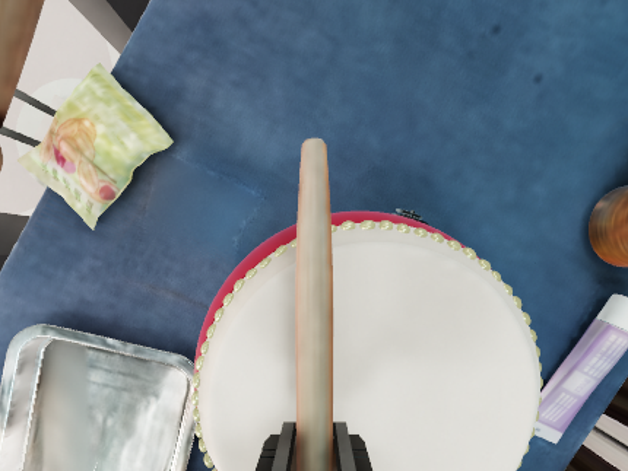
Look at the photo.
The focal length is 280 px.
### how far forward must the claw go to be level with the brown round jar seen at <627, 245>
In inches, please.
5.1in

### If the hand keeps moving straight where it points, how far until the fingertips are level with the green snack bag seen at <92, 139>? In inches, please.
4.7in

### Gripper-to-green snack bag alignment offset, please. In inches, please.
left by 7.3in / up by 7.3in

